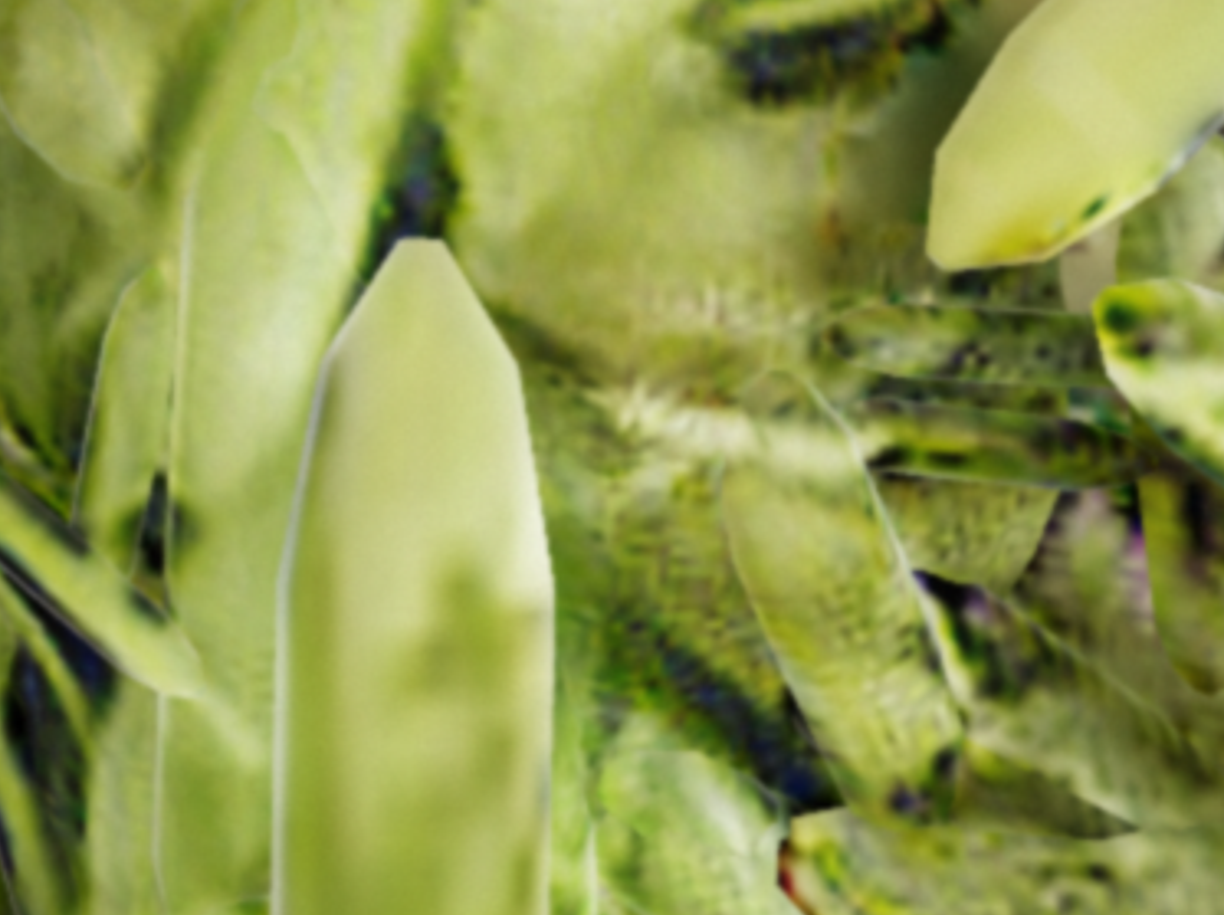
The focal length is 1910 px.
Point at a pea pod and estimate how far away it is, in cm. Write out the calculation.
Position in the image: (405, 867)
Edge pixels: (272, 767), (550, 772)
Size in the image = √((550 − 272)² + (772 − 767)²) = 278 px
Actual size ≈ 1.3 cm
Depth = focal length × actual size ÷ size in the image = 1910 × 1.3 ÷ 278 = 8.9 cm
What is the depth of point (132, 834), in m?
0.139
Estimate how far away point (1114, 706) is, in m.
0.133
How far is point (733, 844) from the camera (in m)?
0.136
